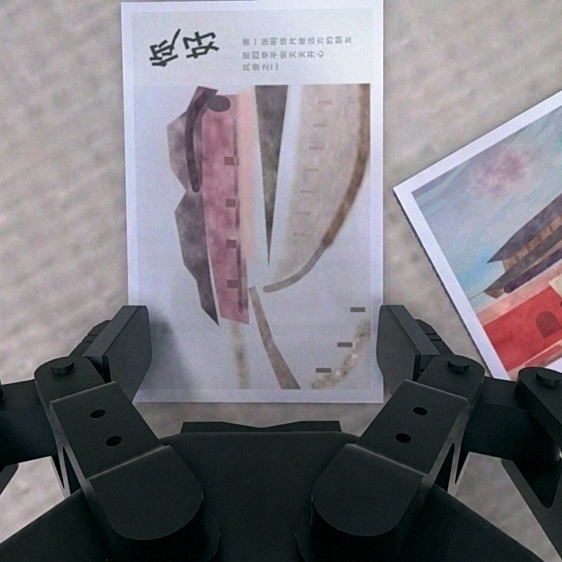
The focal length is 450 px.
Query: Does reaching the surface at 537,311 mean moving the hand left or right? Tell me briefly.
Result: right
Query: Compared with the jaws, is the surface at 526,142 on the left or the right? Tell me briefly.
Result: Right, judging by the image.
Query: Can you confirm the jaws are lined up with the surface at 116,82 to within 0.05 m?
Result: no
